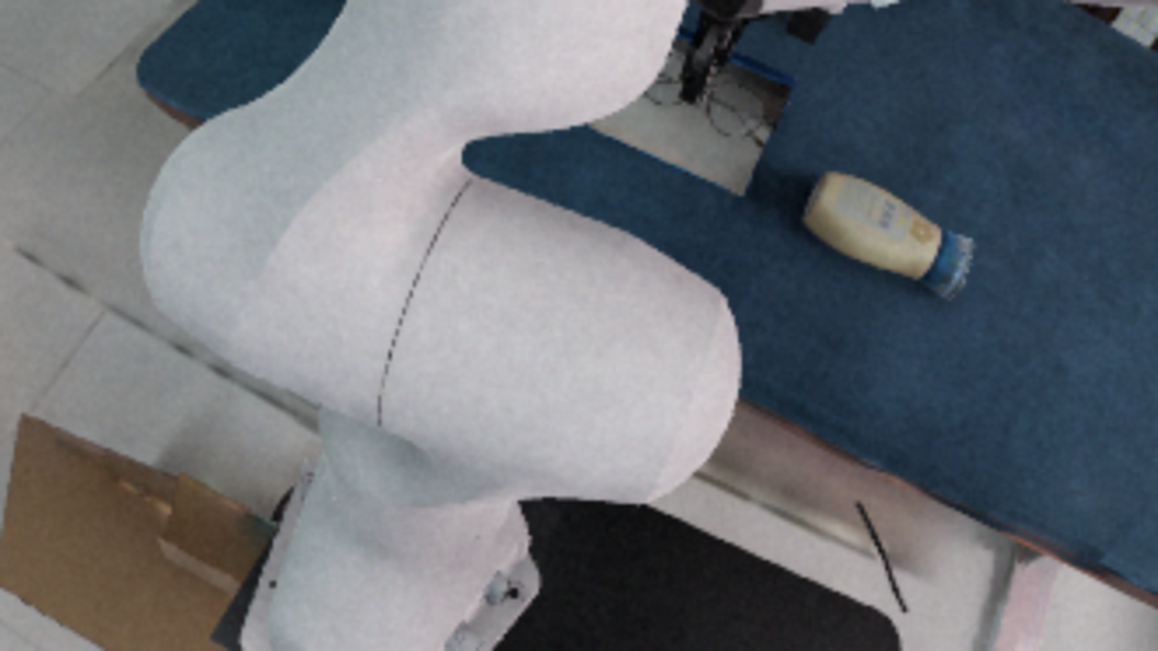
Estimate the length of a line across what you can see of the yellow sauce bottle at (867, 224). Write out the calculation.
Actual span ≈ 12.2 cm
Opposite edges: (811, 196), (933, 257)
Span in pixels = sqrt((933 - 811)^2 + (257 - 196)^2) = 136 px
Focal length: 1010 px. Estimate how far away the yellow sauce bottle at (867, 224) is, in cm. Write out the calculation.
Distance from the camera = focal length * actual span / span in pixels = 1010 * 12.2 / 136 = 90.6 cm
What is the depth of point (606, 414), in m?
0.359
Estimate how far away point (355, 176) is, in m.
0.327
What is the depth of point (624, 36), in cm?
31.1
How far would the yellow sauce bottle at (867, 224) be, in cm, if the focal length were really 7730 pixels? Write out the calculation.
Distance from the camera = focal length * actual span / span in pixels = 7730 * 12.2 / 136 = 693.4 cm
